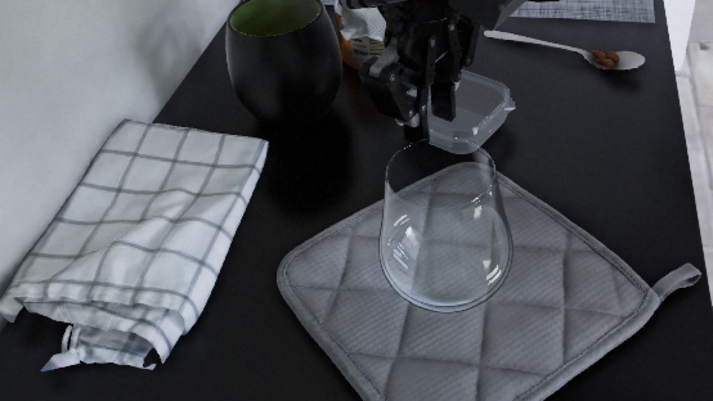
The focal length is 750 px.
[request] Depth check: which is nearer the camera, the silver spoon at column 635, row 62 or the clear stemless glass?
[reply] the clear stemless glass
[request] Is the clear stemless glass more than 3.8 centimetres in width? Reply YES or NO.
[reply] YES
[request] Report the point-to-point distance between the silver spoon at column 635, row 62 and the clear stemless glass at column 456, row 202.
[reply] 29.6 centimetres
